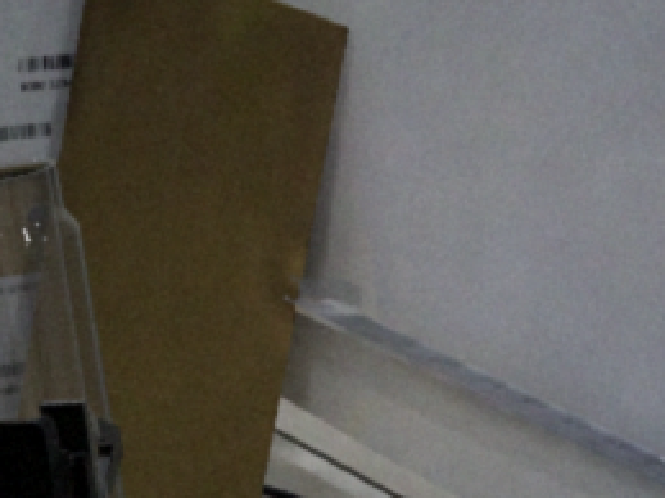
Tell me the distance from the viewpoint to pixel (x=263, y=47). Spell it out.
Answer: one hundred sixty centimetres
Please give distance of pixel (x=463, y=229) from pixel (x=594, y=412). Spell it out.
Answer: eleven centimetres
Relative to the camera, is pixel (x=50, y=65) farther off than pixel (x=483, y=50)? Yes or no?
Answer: yes
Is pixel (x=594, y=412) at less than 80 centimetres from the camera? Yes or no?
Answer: no
